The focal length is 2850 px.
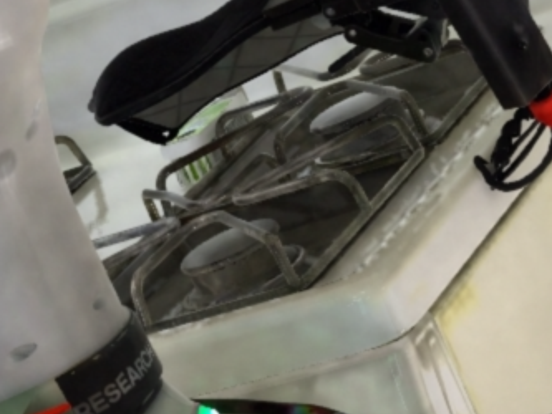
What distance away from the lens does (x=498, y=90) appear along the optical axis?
1604 millimetres

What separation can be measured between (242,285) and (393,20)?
0.186m

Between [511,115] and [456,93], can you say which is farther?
[456,93]

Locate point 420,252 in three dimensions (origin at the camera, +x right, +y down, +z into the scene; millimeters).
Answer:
(81, 26, 1598)

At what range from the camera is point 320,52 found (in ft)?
7.085

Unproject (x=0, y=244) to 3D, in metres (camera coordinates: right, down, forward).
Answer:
(-0.131, 0.018, 1.357)

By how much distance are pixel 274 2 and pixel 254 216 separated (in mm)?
195

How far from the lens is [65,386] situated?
4.503 feet

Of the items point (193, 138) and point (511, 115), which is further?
point (193, 138)

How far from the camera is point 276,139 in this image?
6.148ft

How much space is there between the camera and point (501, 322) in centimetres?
165.9

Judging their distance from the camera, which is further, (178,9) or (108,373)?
(178,9)

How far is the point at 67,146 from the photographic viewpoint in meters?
2.280

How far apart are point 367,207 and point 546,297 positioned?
0.396 ft

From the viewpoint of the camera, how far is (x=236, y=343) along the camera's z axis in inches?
63.15

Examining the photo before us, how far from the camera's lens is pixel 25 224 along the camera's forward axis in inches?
53.65

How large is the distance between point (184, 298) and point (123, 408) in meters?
0.407
